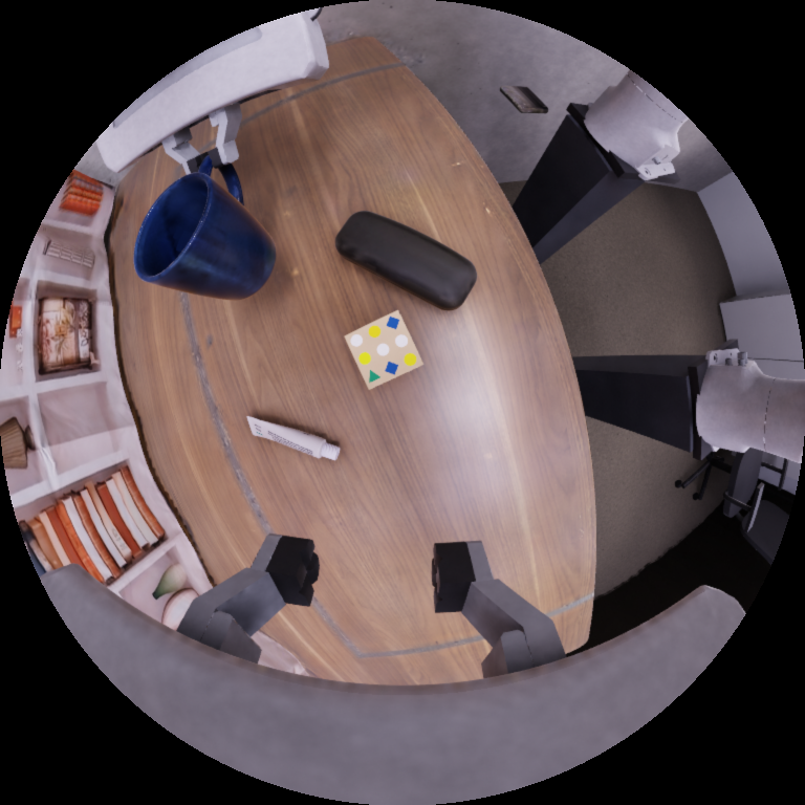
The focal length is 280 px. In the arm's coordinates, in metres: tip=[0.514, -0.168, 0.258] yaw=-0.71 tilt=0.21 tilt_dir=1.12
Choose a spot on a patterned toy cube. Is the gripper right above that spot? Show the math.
Patterned toy cube: at (394, 350)
Where the gripper would land: (405, 418)
Offset right in the picture ~ -0.008 m
Offset up in the picture ~ 0.072 m
Picture right, in the arm's axes = (cos(yaw), sin(yaw)) = (cos(-0.71), sin(-0.71)) = (0.758, -0.652)
Picture up, in the arm's axes = (-sin(yaw), cos(yaw)) = (0.652, 0.758)
Move = offset right * picture right + offset up * picture up = -0.008 * (0.758, -0.652) + 0.072 * (0.652, 0.758) = (0.041, 0.060) m
Goal = tip + move = (0.514, -0.168) + (0.041, 0.060) = (0.555, -0.108) m
Length of the move = sqrt(0.041**2 + 0.060**2) = 0.073 m
Lined up (within 0.02 m)? 0.073 >= 0.02, so no
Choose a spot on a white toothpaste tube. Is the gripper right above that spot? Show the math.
White toothpaste tube: at (262, 429)
Where the gripper would land: (405, 418)
Offset right in the picture ~ -0.174 m
Offset up in the picture ~ -0.014 m
Picture right, in the arm's axes = (cos(yaw), sin(yaw)) = (cos(-0.71), sin(-0.71)) = (0.758, -0.652)
Picture up, in the arm's axes = (-sin(yaw), cos(yaw)) = (0.652, 0.758)
Move = offset right * picture right + offset up * picture up = -0.174 * (0.758, -0.652) + (-0.014) * (0.652, 0.758) = (-0.141, 0.103) m
Goal = tip + move = (0.514, -0.168) + (-0.141, 0.103) = (0.373, -0.065) m
Length of the move = sqrt((-0.141)**2 + 0.103**2) = 0.175 m
Lined up (within 0.02 m)? 0.175 >= 0.02, so no
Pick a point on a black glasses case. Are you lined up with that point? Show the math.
Black glasses case: at (367, 240)
Where the gripper would land: (405, 418)
Offset right in the picture ~ -0.039 m
Offset up in the picture ~ 0.192 m
Picture right, in the arm's axes = (cos(yaw), sin(yaw)) = (cos(-0.71), sin(-0.71)) = (0.758, -0.652)
Picture up, in the arm's axes = (-sin(yaw), cos(yaw)) = (0.652, 0.758)
Move = offset right * picture right + offset up * picture up = -0.039 * (0.758, -0.652) + 0.192 * (0.652, 0.758) = (0.096, 0.171) m
Goal = tip + move = (0.514, -0.168) + (0.096, 0.171) = (0.610, 0.003) m
Length of the move = sqrt(0.096**2 + 0.171**2) = 0.196 m
Lined up (within 0.02 m)? 0.196 >= 0.02, so no
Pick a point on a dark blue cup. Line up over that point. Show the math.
Dark blue cup: at (194, 222)
Where the gripper would land: (405, 418)
Offset right in the picture ~ -0.166 m
Offset up in the picture ~ 0.186 m
Picture right, in the arm's axes = (cos(yaw), sin(yaw)) = (cos(-0.71), sin(-0.71)) = (0.758, -0.652)
Picture up, in the arm's axes = (-sin(yaw), cos(yaw)) = (0.652, 0.758)
Move = offset right * picture right + offset up * picture up = -0.166 * (0.758, -0.652) + 0.186 * (0.652, 0.758) = (-0.005, 0.249) m
Goal = tip + move = (0.514, -0.168) + (-0.005, 0.249) = (0.509, 0.081) m
Length of the move = sqrt((-0.005)**2 + 0.249**2) = 0.249 m
Lined up to begin with (within 0.02 m)? 0.249 >= 0.02, so no
